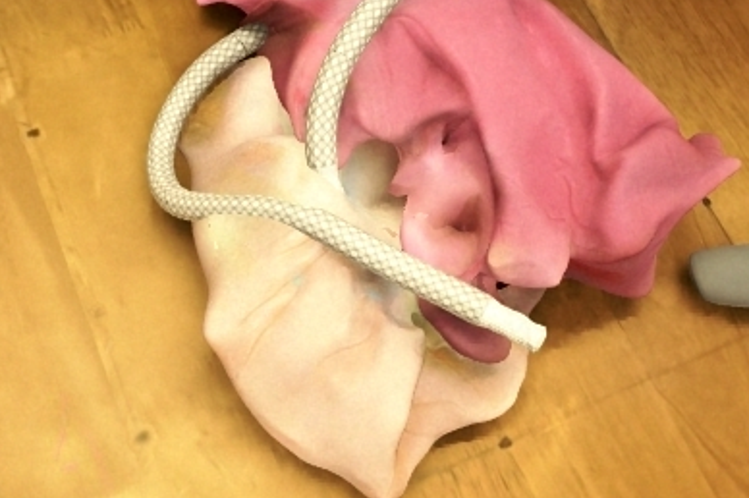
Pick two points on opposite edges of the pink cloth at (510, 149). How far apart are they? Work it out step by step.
Actual size ~ 14.5 cm
Edges: (367, 46), (656, 254)
Size in the image = sqrt((656 - 367)**2 + (254 - 46)**2) = 356 px
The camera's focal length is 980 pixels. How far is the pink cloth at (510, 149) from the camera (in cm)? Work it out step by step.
Depth = focal length * actual size / size in the image = 980 * 14.5 / 356 = 39.9 cm
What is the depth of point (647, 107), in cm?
40.3
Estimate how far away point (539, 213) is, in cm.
38.1
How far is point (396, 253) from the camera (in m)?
0.392
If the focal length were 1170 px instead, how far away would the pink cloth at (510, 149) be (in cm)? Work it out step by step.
Depth = focal length * actual size / size in the image = 1170 * 14.5 / 356 = 47.7 cm
